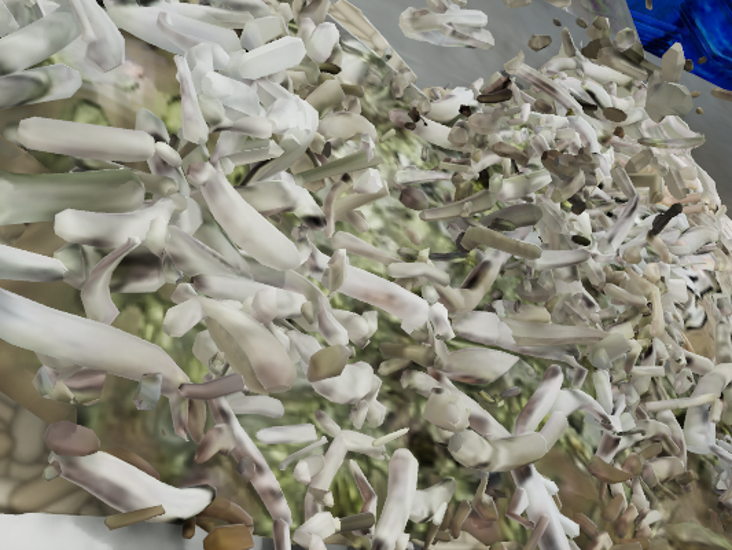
what is distance between point x=696, y=300 and point x=359, y=542
Use mm.

353

what is distance between point x=695, y=220 and point x=625, y=30
Use mm.

298

what is distance between point x=105, y=345 and point x=422, y=392
Use mm.

170

How far from the camera would you say point x=695, y=220 is (mm)?

671

Depth estimate for point x=105, y=345, please. Use mm.

277

How much more depth does point x=400, y=8 have than point x=359, y=542 (mm)?

260

whether point x=696, y=300 is farther from the viewer than point x=625, y=30

Yes.

